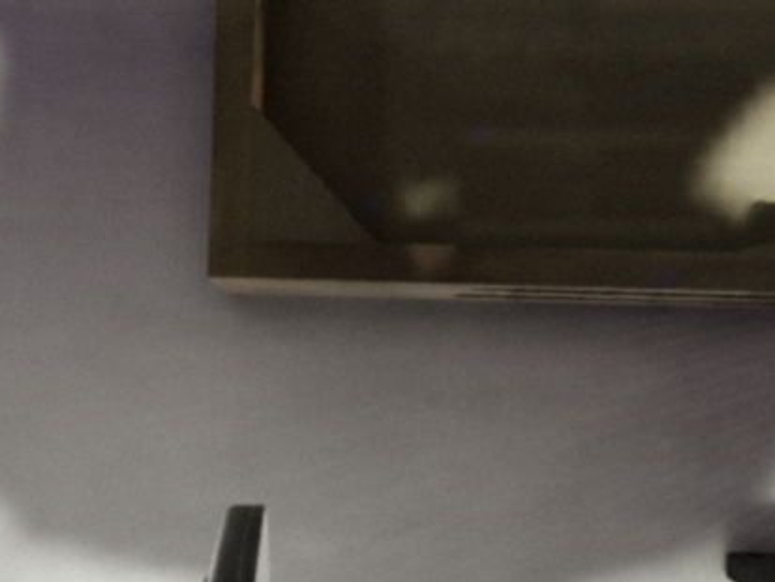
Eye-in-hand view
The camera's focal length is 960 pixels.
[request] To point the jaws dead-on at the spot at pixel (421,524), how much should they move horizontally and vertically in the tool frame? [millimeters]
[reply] 8 left / 43 down
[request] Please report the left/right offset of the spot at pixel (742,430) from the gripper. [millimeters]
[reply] 81 right
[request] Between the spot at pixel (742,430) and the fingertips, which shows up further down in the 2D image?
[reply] the fingertips
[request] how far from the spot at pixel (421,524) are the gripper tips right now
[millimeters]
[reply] 99
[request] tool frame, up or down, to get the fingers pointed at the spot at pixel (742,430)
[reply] down
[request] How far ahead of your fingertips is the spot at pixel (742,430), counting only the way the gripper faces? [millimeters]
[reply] 99
